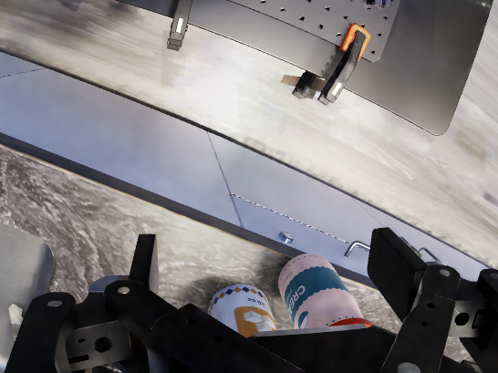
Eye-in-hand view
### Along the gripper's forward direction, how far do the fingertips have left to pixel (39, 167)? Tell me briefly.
Around 0.256 metres forward.

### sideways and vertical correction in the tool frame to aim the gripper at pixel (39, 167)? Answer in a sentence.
The gripper should go 0.190 metres left and 0.033 metres down.

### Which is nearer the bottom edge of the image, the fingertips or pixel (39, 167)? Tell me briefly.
The fingertips are closer to the bottom edge than pixel (39, 167).

